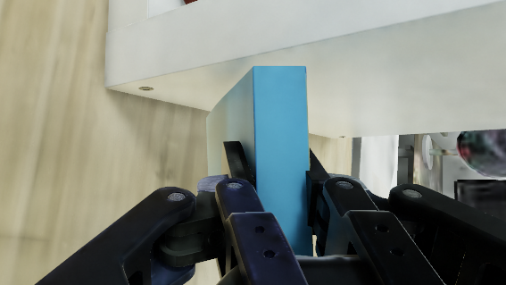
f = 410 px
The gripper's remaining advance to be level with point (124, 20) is 115mm.
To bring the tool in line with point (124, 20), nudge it left.
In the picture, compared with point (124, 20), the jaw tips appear lower.
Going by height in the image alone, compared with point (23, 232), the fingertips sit higher.
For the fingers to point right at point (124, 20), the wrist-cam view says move up.
